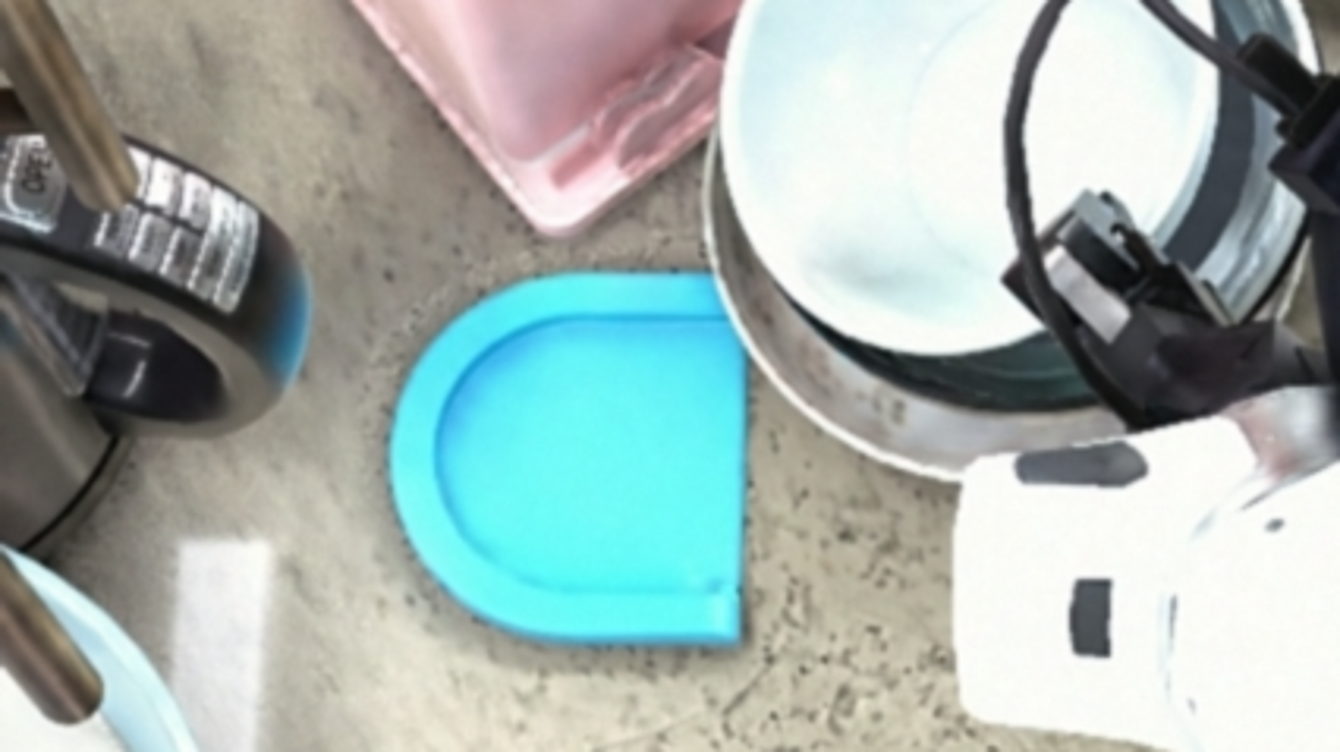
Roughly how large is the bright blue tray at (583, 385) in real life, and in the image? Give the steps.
Real span ~ 11.1 cm
Edge pixels: (569, 274), (569, 645)
Span in pixels = 645 - 274 = 371 px
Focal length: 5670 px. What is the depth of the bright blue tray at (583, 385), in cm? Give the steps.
Depth = focal length * real span / span in pixels = 5670 * 11.1 / 371 = 169.6 cm
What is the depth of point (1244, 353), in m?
1.409
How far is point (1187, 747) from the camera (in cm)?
136.2
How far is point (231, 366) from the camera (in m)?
1.521
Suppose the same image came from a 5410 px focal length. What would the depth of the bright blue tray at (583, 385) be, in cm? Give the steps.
Depth = focal length * real span / span in pixels = 5410 * 11.1 / 371 = 161.9 cm
